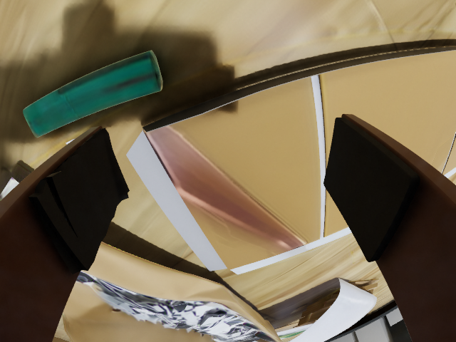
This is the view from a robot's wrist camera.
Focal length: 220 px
Prompt: Pixel (439,166): how do the jaws need to move on all three axes to get there? Report lengths in inches.
Response: right: 11.4, down: 2.6, forward: 4.2

Prompt: Nearest to the fingers out of pixel (113,313) and pixel (288,204)?
Response: pixel (288,204)

